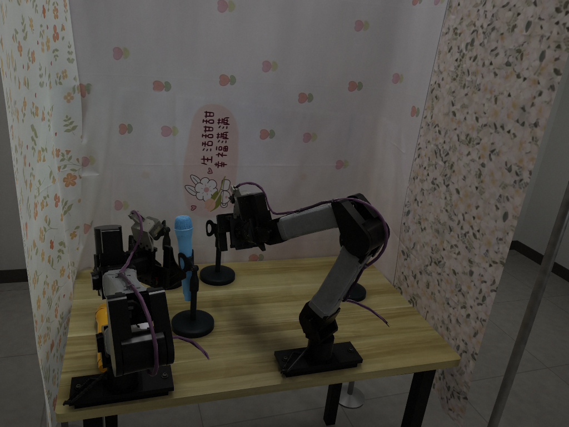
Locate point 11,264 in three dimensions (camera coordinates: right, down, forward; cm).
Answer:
(-155.2, 28.9, 268.8)

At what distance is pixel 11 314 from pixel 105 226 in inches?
71.32

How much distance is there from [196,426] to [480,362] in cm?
148.5

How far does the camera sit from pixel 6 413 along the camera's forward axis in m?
1.86

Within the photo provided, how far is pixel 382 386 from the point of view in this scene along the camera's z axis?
7.262 ft

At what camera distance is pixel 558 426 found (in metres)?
2.09

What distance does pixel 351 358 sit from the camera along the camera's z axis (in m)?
1.17

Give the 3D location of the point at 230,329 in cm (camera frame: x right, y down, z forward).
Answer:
(-14.6, 31.3, 127.3)

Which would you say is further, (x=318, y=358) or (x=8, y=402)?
(x=8, y=402)

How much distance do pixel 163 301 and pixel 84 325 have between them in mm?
574

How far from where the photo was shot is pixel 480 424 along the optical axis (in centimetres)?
205.2

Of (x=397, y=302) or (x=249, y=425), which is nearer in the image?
(x=397, y=302)

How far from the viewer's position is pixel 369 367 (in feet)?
3.89

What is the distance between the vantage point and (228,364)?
1144 millimetres

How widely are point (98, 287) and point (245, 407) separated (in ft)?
4.20

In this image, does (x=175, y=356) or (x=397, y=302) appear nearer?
(x=175, y=356)

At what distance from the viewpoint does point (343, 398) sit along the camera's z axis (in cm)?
209.3
